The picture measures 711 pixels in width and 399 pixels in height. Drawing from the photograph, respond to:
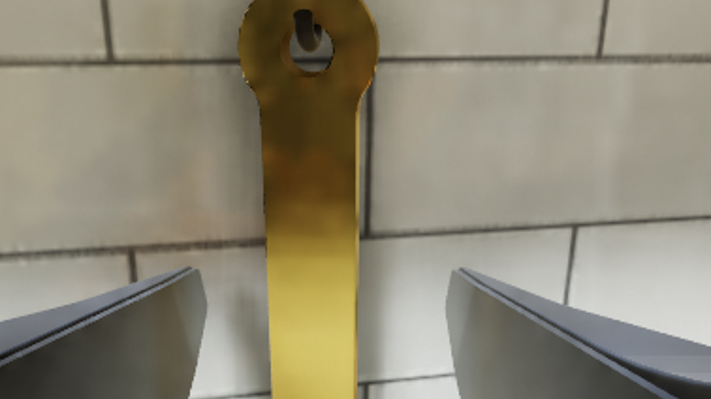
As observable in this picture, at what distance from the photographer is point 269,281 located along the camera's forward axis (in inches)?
4.28

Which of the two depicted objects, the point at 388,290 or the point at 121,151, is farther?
the point at 388,290

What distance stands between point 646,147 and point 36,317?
0.419 feet

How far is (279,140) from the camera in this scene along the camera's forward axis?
0.101 meters

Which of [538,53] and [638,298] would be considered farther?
[638,298]

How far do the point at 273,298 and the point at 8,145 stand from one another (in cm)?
5.8

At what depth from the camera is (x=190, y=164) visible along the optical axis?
0.401ft

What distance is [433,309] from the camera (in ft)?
0.469

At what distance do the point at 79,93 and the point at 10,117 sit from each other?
0.044 feet

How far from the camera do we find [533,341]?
6.9 cm

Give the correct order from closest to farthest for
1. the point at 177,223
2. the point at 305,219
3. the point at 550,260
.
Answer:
the point at 305,219 → the point at 177,223 → the point at 550,260

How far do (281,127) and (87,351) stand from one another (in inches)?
1.90

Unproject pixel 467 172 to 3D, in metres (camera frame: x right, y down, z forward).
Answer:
(0.024, -0.006, 0.135)

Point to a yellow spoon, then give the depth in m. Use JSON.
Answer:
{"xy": [307, 300], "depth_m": 0.109}

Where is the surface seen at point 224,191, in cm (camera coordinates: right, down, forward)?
(-2.7, -0.2, 12.5)

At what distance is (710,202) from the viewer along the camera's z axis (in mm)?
149

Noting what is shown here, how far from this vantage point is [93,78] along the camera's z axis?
0.374 feet

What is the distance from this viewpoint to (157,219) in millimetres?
124
